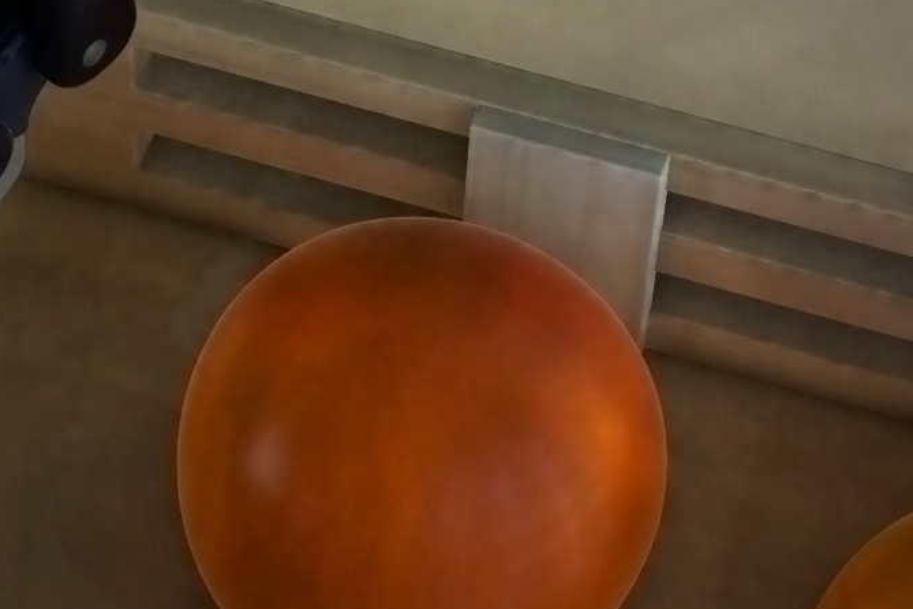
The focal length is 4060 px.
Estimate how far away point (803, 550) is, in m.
0.63
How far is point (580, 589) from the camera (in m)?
0.57
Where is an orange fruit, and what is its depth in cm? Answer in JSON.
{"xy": [396, 392], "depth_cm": 55.8}
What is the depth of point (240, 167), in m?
0.67
